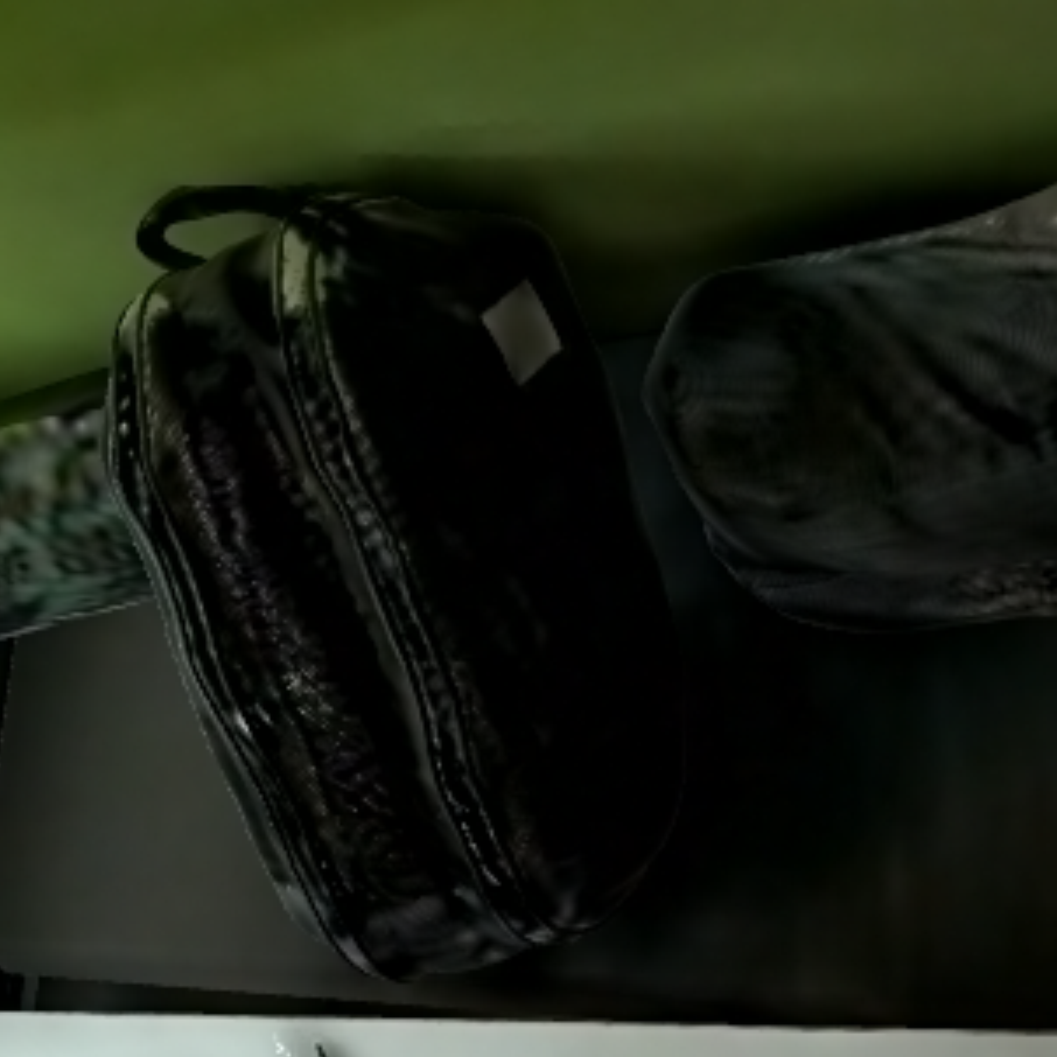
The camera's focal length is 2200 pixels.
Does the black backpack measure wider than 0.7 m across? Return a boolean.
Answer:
false
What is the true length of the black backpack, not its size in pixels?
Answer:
0.57 m
